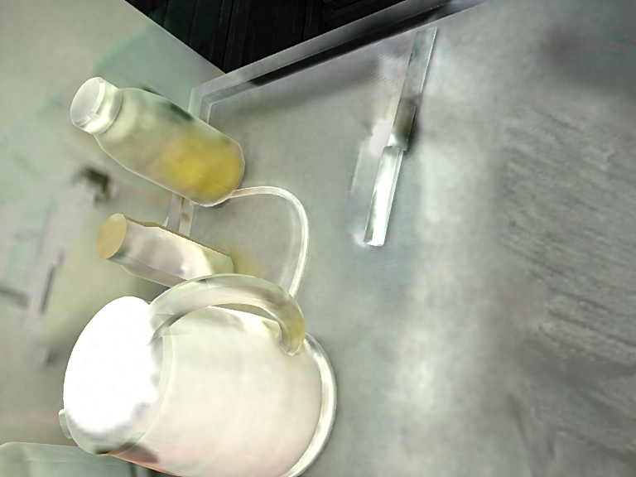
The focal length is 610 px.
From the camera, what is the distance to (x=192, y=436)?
1.613ft

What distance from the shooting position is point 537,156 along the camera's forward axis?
56.4 centimetres

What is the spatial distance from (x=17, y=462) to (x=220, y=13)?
2.957 feet

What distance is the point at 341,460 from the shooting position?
58.6 centimetres

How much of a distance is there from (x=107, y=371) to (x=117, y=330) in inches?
1.29

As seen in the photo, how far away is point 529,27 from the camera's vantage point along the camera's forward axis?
61.4 cm

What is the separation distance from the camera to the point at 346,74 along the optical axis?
0.753 m

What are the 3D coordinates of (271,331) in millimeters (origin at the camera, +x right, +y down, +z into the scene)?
(-44, 88, 580)

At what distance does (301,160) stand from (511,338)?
345mm

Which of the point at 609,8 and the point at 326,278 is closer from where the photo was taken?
the point at 609,8

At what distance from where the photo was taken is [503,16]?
639mm

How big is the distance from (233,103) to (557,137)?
475 millimetres

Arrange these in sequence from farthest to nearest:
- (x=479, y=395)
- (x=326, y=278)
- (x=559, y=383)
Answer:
(x=326, y=278), (x=479, y=395), (x=559, y=383)

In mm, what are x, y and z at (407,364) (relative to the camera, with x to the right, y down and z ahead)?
(84, 118, 576)

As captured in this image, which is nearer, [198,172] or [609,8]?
[609,8]

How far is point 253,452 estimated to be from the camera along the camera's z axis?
53.5cm

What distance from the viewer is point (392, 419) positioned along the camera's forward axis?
22.36 inches
